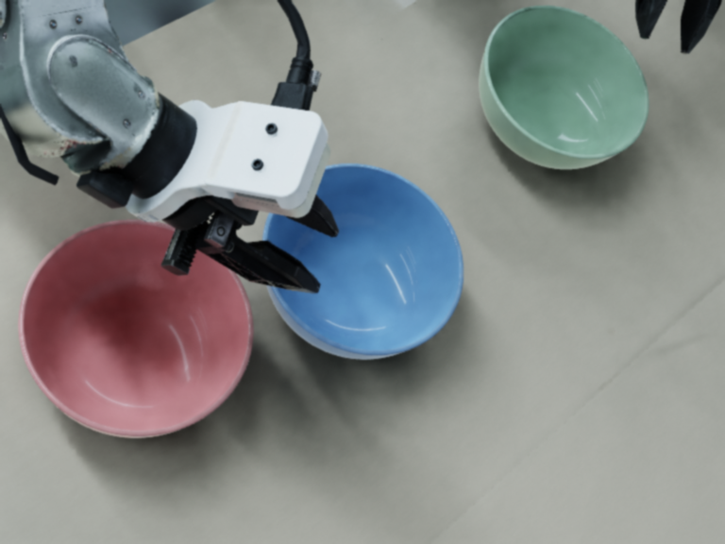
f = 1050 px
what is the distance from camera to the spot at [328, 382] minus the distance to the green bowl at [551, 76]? -15.0 cm.
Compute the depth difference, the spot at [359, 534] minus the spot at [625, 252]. -14.7 cm.
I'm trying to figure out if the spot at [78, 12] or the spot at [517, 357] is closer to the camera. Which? The spot at [78, 12].
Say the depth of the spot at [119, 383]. 64.3 cm.
